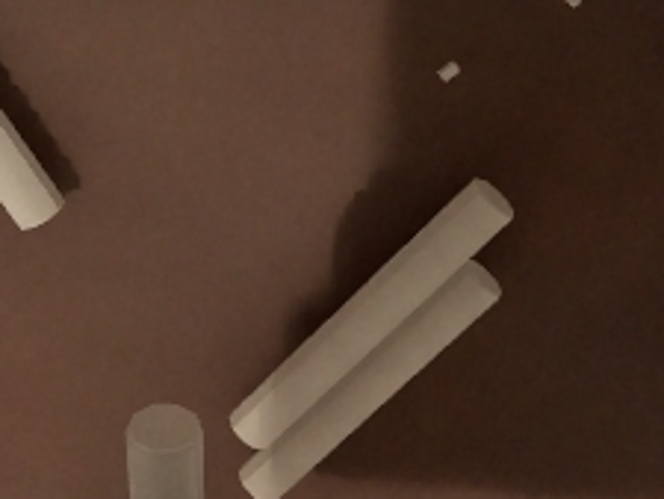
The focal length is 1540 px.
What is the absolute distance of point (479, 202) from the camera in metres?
0.13

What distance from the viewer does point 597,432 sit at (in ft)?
0.49

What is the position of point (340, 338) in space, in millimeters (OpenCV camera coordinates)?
(1, 8, 137)

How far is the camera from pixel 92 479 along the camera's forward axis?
149 millimetres

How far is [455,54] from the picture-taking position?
0.13 meters

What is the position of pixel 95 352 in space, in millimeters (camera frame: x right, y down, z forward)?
(-22, 10, 142)

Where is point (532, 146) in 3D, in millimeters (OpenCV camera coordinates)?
(17, -9, 134)

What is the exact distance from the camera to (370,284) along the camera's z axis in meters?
0.14

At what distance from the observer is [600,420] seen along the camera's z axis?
0.15 meters

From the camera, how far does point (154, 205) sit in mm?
134

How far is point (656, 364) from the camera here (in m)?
0.14

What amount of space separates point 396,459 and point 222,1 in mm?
50

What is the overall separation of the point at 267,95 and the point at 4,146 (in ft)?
0.07

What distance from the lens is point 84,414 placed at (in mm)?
145
